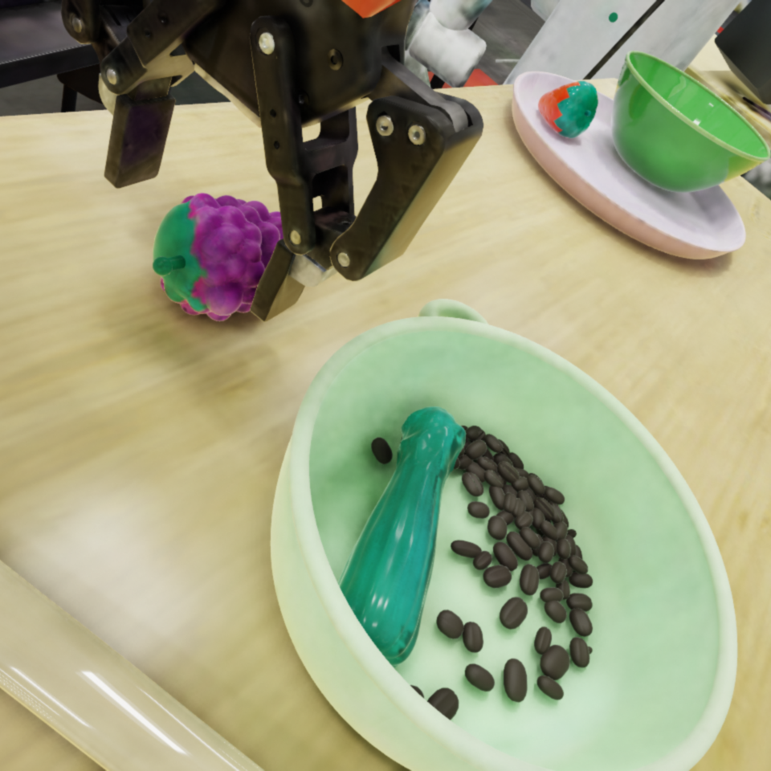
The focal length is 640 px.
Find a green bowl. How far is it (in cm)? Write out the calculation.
Pixel: (673, 118)
Opposite edges: (615, 90), (736, 176)
Size in pixels = √((736 - 615)² + (176 - 90)²) = 148 px
True size ≈ 13.1 cm
Depth = focal length · true size / size in pixels = 640 · 13.1 / 148 = 56.6 cm
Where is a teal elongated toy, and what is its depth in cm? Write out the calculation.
Pixel: (409, 502)
Opposite edges: (365, 524), (436, 542)
Size in pixels = √((436 - 365)² + (542 - 524)²) = 73 px
True size ≈ 2.4 cm
Depth = focal length · true size / size in pixels = 640 · 2.4 / 73 = 21.0 cm
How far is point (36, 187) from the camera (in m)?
0.265
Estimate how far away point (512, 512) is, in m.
0.257
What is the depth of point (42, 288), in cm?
23.6
